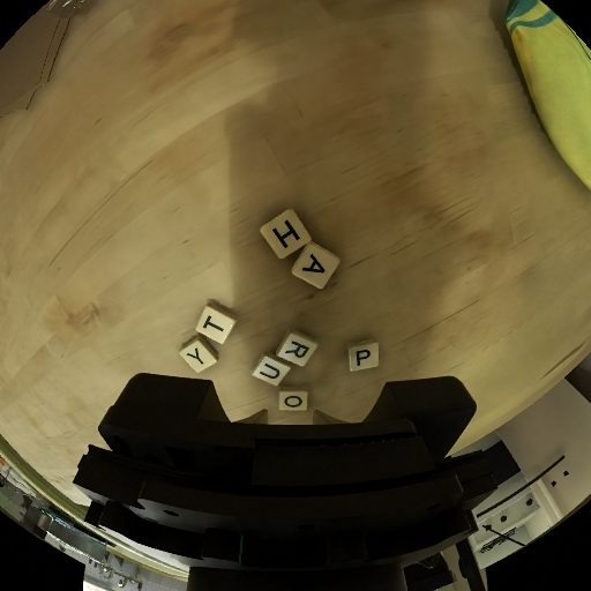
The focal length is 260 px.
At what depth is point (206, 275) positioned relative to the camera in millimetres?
138

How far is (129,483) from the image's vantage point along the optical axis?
3.1 cm

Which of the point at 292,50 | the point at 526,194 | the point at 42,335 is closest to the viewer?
the point at 292,50

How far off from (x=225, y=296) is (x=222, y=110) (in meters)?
0.099

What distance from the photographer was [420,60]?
0.305 feet

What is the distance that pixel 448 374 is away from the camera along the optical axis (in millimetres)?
170

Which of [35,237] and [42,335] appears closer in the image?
[35,237]

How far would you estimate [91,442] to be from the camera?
205 mm

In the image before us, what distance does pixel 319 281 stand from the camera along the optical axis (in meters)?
0.135

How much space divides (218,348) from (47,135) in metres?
0.192

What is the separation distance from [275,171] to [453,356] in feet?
0.547

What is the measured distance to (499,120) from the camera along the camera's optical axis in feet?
0.338

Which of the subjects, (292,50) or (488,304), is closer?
(292,50)

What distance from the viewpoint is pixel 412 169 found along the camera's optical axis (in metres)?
0.118

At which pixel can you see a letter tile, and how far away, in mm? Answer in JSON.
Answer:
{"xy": [314, 264], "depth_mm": 132}

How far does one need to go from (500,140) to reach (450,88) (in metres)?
0.045

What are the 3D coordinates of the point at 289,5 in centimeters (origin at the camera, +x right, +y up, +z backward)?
(-0.3, 15.7, -8.0)

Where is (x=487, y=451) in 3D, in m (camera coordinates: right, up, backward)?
(1.241, -1.010, -1.178)
